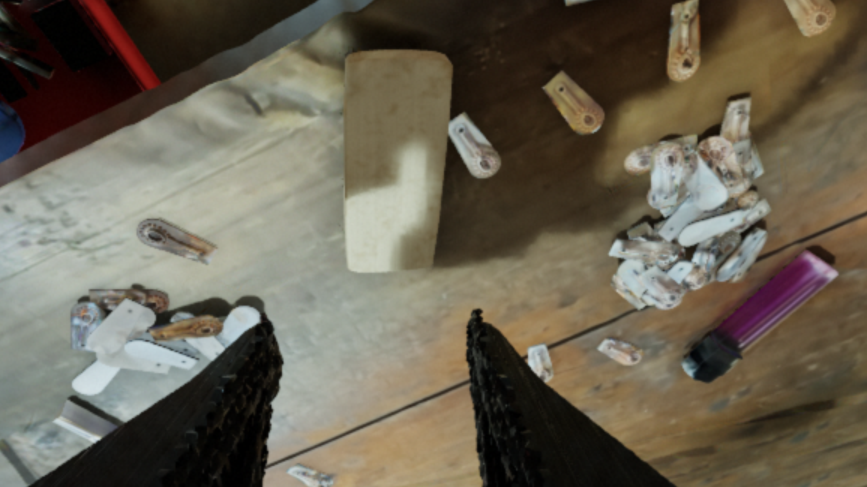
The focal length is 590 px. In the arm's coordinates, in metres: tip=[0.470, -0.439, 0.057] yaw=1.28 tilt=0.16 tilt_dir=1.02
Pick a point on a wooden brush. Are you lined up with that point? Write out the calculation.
Wooden brush: pixel (404, 171)
Where the gripper would land: (356, 221)
Error right in the picture ~ 0.016 m
Error up in the picture ~ 0.017 m
Picture right, in the arm's axes = (cos(yaw), sin(yaw)) = (cos(1.28), sin(1.28)) = (0.287, 0.958)
Picture up, in the arm's axes = (-sin(yaw), cos(yaw)) = (-0.958, 0.287)
Move = error right * picture right + error up * picture up = 0.016 * (0.287, 0.958) + 0.017 * (-0.958, 0.287) = (-0.012, 0.020) m
New position = tip + move = (0.470, -0.439) + (-0.012, 0.020) = (0.458, -0.419) m
Distance to move = sqrt((-0.012)**2 + 0.020**2) = 0.023 m
Lined up (within 0.02 m)? 0.023 >= 0.02, so no
